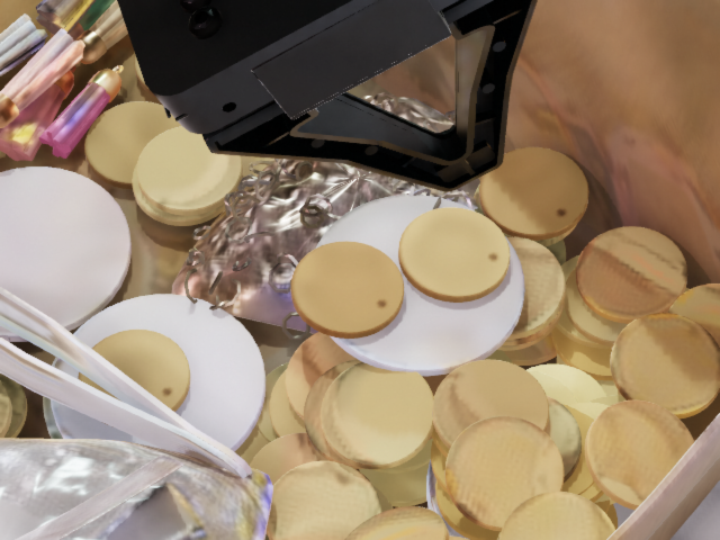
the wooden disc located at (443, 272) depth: 570 mm
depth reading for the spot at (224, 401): 570 mm
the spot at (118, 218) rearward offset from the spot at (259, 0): 207 mm
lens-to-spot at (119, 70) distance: 627 mm
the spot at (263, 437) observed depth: 567 mm
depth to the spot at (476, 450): 541 mm
